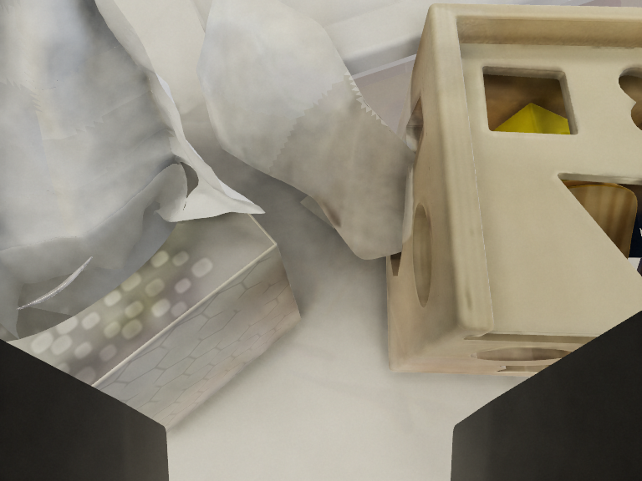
Query: Where do I need to move, side to side and up and down, to be pointing at the loose tissue at (284,77)?
Result: left 1.4cm; up 9.2cm
Query: Where do I need to move, side to side and up and down, to be pointing at the spot at pixel (308,242)?
Result: left 0.7cm; up 0.6cm
Query: Where do I need to move, side to side and up and down, to be pointing at the spot at pixel (246,66)?
Result: left 2.9cm; up 9.5cm
Query: Where do I need to move, side to side and up and down, to be pointing at the spot at pixel (291,45)?
Result: left 1.0cm; up 10.3cm
Query: How far away from the viewer does the loose tissue at (284,77) sit?
Result: 17.6cm
Query: Tell me the along-axis distance from the gripper's tips to the spot at pixel (308,242).
Result: 21.6cm
Query: how far is the spot at pixel (291,45) in front of gripper along the direction its pointing
Result: 11.4cm
